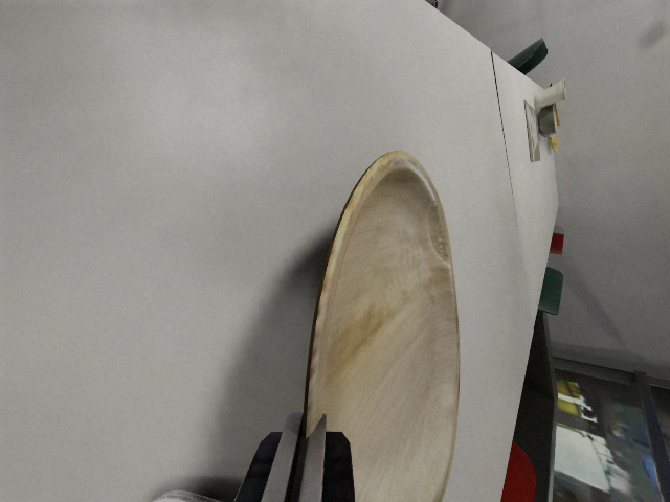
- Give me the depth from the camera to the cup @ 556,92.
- 36.9 inches
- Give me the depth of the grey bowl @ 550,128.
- 40.0 inches
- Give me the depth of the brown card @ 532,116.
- 35.8 inches
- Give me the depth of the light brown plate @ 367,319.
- 5.8 inches
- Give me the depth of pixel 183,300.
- 4.0 inches
